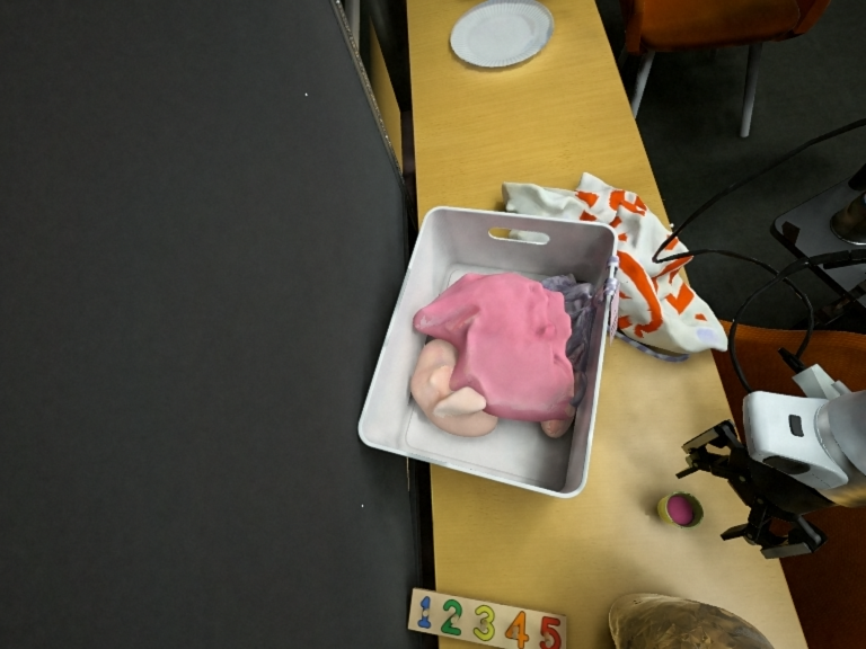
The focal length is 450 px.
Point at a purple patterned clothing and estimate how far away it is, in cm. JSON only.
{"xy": [576, 301], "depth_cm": 66.1}
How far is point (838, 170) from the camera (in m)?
1.58
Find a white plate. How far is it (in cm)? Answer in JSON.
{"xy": [478, 29], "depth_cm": 110.4}
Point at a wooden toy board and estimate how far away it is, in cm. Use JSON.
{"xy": [501, 629], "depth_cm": 59.8}
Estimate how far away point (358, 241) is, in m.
0.65
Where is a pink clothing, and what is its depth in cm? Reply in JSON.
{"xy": [502, 312], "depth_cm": 63.5}
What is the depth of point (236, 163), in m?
0.35
